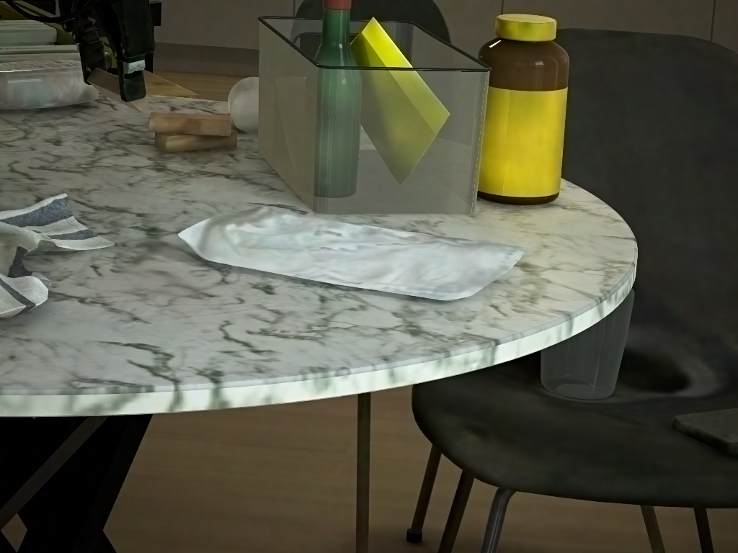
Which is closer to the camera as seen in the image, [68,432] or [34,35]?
[68,432]

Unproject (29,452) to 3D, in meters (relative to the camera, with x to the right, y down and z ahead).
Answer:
(-0.272, 0.141, 1.893)

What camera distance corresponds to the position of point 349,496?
11.447ft

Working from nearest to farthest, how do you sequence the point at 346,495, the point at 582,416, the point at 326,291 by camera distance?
the point at 326,291
the point at 582,416
the point at 346,495

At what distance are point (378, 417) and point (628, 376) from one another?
4.314ft

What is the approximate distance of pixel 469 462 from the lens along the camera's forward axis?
2251 millimetres

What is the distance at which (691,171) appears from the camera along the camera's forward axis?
8.636ft

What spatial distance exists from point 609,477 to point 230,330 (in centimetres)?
73.6

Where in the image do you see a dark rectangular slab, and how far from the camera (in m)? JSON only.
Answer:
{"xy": [708, 433], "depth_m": 2.329}

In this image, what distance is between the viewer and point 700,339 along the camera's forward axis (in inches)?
103.25

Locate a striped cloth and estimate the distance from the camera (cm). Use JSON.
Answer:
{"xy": [23, 230], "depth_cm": 177.6}

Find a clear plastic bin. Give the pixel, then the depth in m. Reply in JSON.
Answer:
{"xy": [355, 157], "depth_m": 1.968}

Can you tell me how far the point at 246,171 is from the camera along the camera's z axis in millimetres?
2123

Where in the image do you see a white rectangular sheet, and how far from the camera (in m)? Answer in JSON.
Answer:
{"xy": [360, 261], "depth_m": 1.798}

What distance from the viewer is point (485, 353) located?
1626 mm

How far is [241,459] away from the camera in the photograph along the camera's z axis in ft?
11.88

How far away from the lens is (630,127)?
2.63 meters

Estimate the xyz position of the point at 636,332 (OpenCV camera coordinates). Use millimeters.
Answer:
(298, 62, 2627)

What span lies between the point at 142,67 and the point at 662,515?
1666 mm

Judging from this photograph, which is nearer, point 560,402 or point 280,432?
point 560,402

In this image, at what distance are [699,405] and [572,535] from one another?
2.980ft
